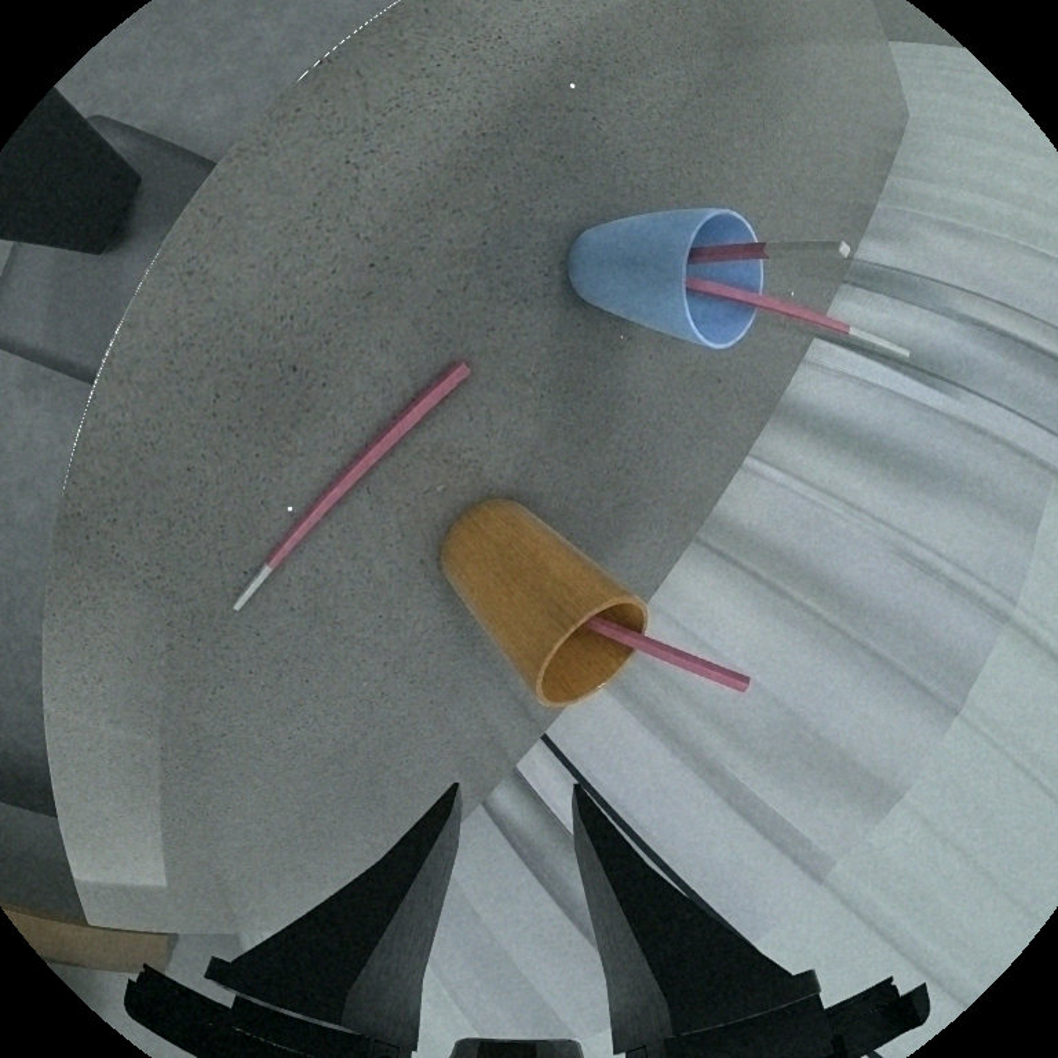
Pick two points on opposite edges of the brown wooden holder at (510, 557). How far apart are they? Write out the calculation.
Actual span ≈ 14.8 cm
Opposite edges: (458, 518), (615, 675)
Span in the image = √((615 − 458)² + (675 − 518)²) = 222 px
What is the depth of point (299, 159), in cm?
14.6
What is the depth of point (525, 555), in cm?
26.2
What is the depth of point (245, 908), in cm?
41.0
